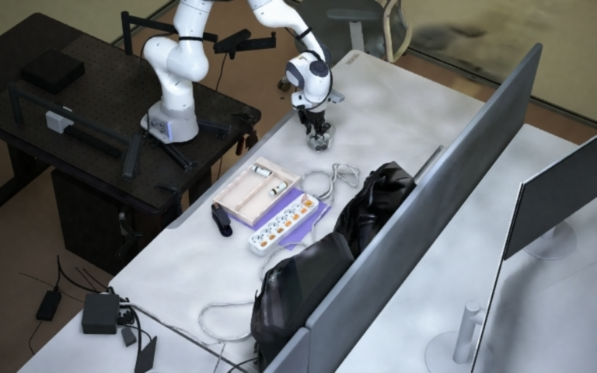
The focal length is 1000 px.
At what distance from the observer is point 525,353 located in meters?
3.201

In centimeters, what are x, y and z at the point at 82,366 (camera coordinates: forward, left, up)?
(311.0, 66.9, -55.8)

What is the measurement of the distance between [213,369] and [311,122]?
40.64 inches

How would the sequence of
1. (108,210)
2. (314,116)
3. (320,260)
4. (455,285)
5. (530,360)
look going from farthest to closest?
(108,210), (314,116), (455,285), (530,360), (320,260)

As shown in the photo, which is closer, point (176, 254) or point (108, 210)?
point (176, 254)

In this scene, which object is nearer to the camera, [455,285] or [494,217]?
[455,285]

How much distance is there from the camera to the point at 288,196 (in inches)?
144.03

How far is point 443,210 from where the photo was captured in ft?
11.402

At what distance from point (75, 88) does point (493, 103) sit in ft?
5.428

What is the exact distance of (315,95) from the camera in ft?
11.563

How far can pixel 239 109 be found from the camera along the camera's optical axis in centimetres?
394.9

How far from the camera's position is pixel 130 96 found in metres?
3.978

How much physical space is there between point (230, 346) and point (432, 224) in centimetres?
81.1

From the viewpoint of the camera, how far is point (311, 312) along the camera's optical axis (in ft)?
9.186

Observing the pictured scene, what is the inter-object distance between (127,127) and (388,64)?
1.143 metres

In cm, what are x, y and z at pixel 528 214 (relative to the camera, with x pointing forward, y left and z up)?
(320.3, -73.6, -9.1)

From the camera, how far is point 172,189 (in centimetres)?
356.7

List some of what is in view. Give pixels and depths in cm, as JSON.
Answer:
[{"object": "small black computer", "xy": [100, 311], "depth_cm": 319.7}, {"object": "black stapler", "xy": [226, 231], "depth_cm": 350.7}, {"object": "beige tray", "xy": [242, 200], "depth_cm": 359.7}, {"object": "coiled white cable", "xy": [335, 174], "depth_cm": 371.0}, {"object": "white power strip", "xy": [266, 238], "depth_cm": 345.4}]
